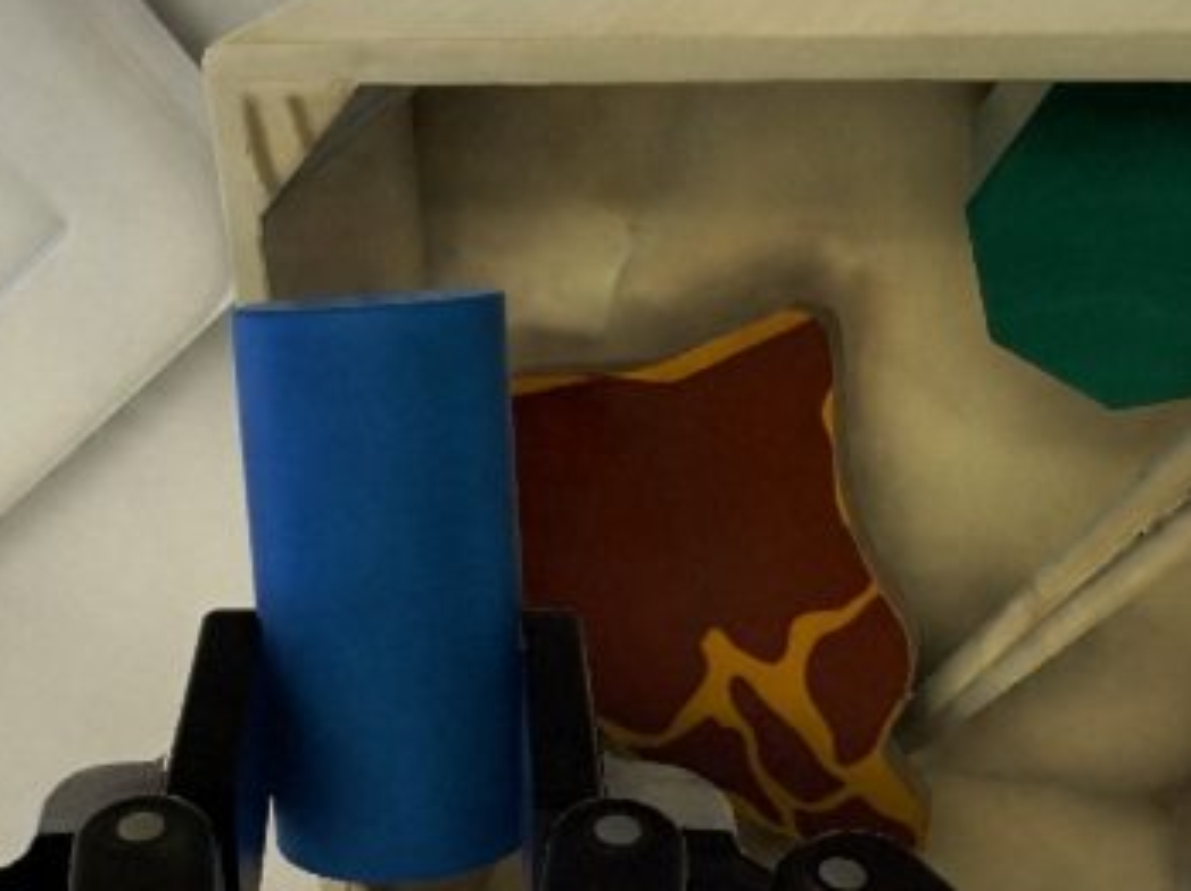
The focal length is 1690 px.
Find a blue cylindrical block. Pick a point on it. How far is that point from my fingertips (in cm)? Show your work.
Where the fingertips would meet: at (398, 678), depth ~ 19.2 cm
Blue cylindrical block: at (383, 469), depth ~ 17.1 cm
Ahead = object depth - fingertip depth = 17.1 - 19.2 = -2.1 cm
Right of the fingertips ~ -0.1 cm
Down from the fingertips ~ -2.3 cm
Straight-line distance = sqrt(ahead**2 + right**2 + down**2) = sqrt((-2.1)**2 + (-0.1)**2 + (-2.3)**2) = 3.1 cm
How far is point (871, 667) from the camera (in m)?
0.238
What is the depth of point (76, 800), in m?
0.160
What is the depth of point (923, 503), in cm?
24.7
